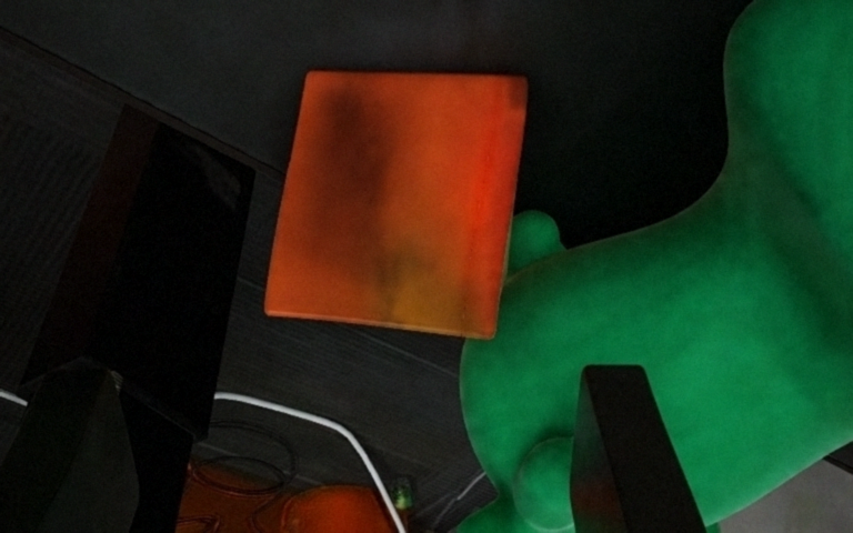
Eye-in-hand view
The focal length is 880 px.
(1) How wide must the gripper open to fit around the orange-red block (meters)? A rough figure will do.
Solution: 0.04 meters
